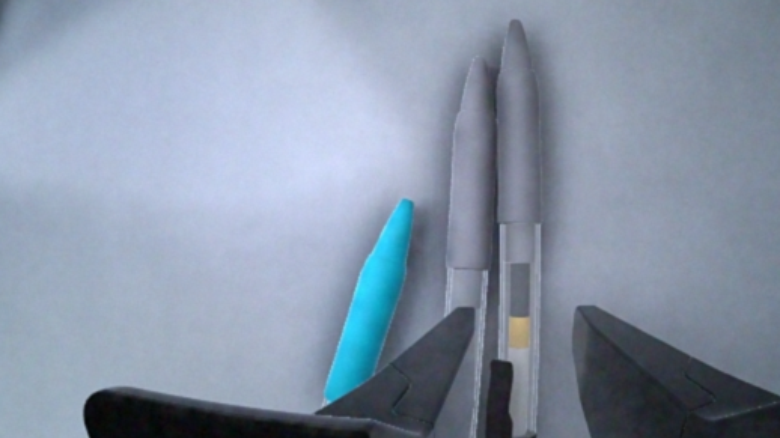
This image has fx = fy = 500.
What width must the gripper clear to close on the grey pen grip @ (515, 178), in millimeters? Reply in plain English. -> For the grey pen grip @ (515, 178), the width is 11 mm.
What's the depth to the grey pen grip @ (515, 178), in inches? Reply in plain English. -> The depth of the grey pen grip @ (515, 178) is 5 in.
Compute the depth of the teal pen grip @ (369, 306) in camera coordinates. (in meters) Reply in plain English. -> The estimated depth of the teal pen grip @ (369, 306) from the camera is 0.12 m.
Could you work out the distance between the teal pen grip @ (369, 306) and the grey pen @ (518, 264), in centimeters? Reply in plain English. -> The segment joining the teal pen grip @ (369, 306) and the grey pen @ (518, 264) has a length of 4 cm.
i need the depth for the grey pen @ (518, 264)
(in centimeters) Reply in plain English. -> The grey pen @ (518, 264) has a depth from the camera of 12 cm.
